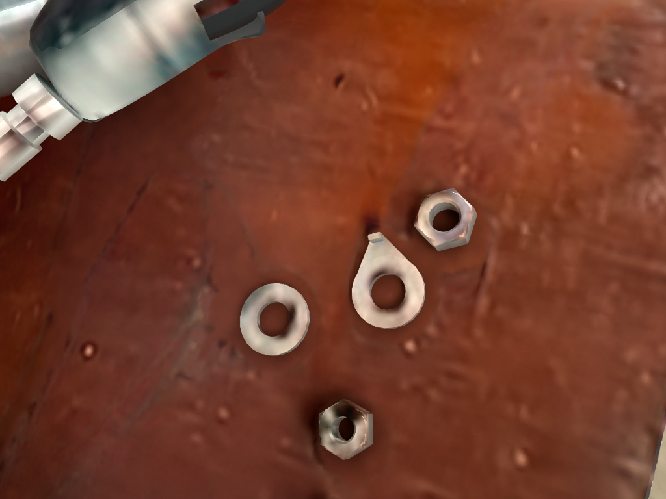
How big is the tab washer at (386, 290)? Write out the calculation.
Actual size ≈ 1.8 cm
Endpoints: (361, 265), (414, 317)
Apparent size = √((414 − 361)² + (317 − 265)²) = 74 px
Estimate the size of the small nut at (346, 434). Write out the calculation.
Actual size ≈ 1.2 cm
Endpoints: (346, 399), (346, 459)
Apparent size = 459 − 399 = 60 px
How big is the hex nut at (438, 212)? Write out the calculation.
Actual size ≈ 1.4 cm
Endpoints: (422, 196), (468, 241)
Apparent size = √((468 − 422)² + (241 − 196)²) = 64 px
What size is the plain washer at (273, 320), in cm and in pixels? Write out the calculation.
Actual size ≈ 1.7 cm
Endpoints: (258, 352), (291, 287)
Apparent size = √((291 − 258)² + (352 − 287)²) = 73 px
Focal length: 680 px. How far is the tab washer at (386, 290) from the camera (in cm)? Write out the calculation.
Distance = focal length × actual size ÷ apparent size = 680 × 1.8 ÷ 74 = 16.5 cm
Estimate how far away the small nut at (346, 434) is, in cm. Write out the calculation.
Distance = focal length × actual size ÷ apparent size = 680 × 1.2 ÷ 60 = 13.6 cm
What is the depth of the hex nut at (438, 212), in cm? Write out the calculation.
Distance = focal length × actual size ÷ apparent size = 680 × 1.4 ÷ 64 = 14.9 cm
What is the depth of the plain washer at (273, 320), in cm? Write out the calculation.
Distance = focal length × actual size ÷ apparent size = 680 × 1.7 ÷ 73 = 15.8 cm
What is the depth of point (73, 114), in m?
0.115
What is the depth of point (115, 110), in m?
0.121
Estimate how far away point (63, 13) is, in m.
0.117
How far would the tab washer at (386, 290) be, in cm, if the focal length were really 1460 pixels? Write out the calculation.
Distance = focal length × actual size ÷ apparent size = 1460 × 1.8 ÷ 74 = 35.5 cm
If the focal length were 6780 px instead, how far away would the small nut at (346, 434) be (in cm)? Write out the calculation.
Distance = focal length × actual size ÷ apparent size = 6780 × 1.2 ÷ 60 = 135.6 cm
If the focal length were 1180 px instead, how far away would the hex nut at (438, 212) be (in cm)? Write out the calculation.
Distance = focal length × actual size ÷ apparent size = 1180 × 1.4 ÷ 64 = 25.8 cm
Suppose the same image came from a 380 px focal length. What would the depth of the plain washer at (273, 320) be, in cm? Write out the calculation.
Distance = focal length × actual size ÷ apparent size = 380 × 1.7 ÷ 73 = 8.8 cm
